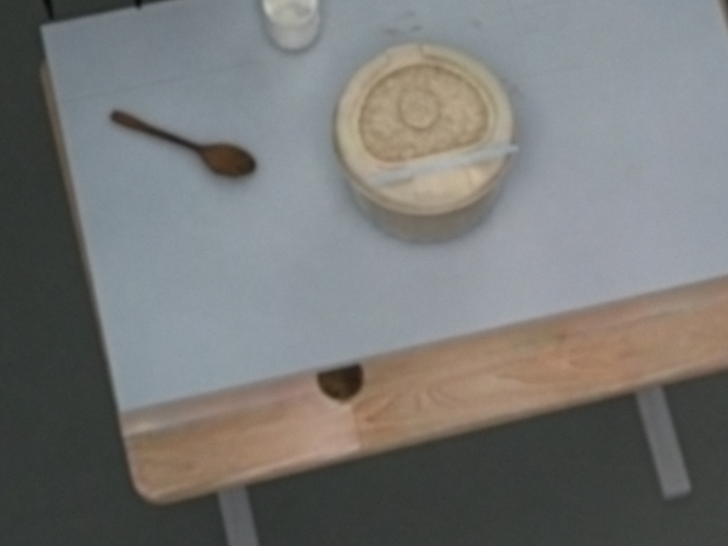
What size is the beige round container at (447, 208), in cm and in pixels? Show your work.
Actual size ≈ 22.0 cm
Opposite edges: (385, 51), (470, 225)
Size in pixels = √((470 − 385)² + (225 − 51)²) = 194 px
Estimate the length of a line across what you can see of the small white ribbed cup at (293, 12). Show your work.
Actual size ≈ 6.3 cm
Opposite edges: (264, 16), (317, 10)
Size in pixels = √((317 − 264)² + (16 − 10)²) = 53 px
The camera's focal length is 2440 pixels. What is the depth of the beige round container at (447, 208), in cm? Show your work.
Distance = focal length × actual size ÷ size in pixels = 2440 × 22.0 ÷ 194 = 276.7 cm
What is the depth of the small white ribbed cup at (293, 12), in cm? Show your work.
Distance = focal length × actual size ÷ size in pixels = 2440 × 6.3 ÷ 53 = 290.0 cm
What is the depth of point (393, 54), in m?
2.757
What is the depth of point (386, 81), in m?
2.756
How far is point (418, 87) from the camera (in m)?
2.757
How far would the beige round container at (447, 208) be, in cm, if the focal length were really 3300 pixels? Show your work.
Distance = focal length × actual size ÷ size in pixels = 3300 × 22.0 ÷ 194 = 374.2 cm
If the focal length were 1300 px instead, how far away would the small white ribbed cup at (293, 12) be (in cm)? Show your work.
Distance = focal length × actual size ÷ size in pixels = 1300 × 6.3 ÷ 53 = 154.5 cm
